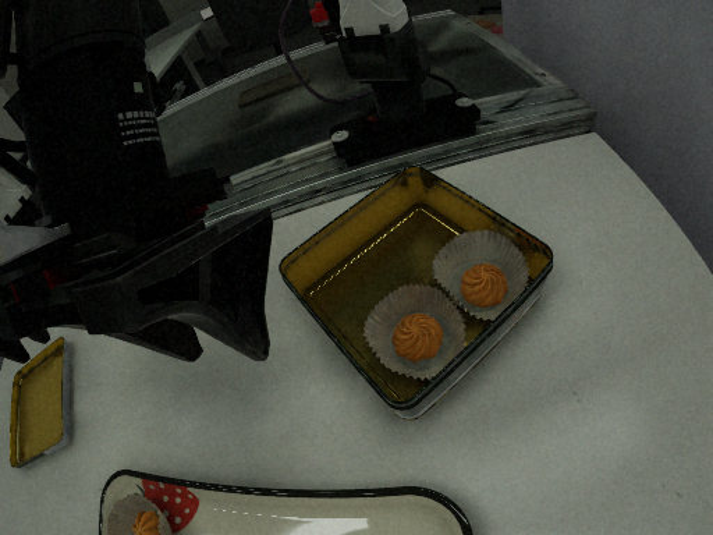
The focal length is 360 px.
The nearer to the camera, of the orange cookie at pixel 483,286 and the gold rectangular tin lid at pixel 46,388, is the orange cookie.
Comparing how far the spot at pixel 68,389 and the paper cup at pixel 393,307 are from the camera, the nearer is the paper cup at pixel 393,307.
Measured from the camera, the farther of the spot at pixel 120,275 and the spot at pixel 483,206 is the spot at pixel 483,206.
Seen from the camera, the spot at pixel 340,470 lies at a depth of 250 mm.
From the lens, the spot at pixel 4,283 is about 89 mm away.
In this image, the depth of the spot at pixel 664,80 is roughly 258 mm.
Along the camera's viewing axis, the spot at pixel 344,453 is 258 mm out.
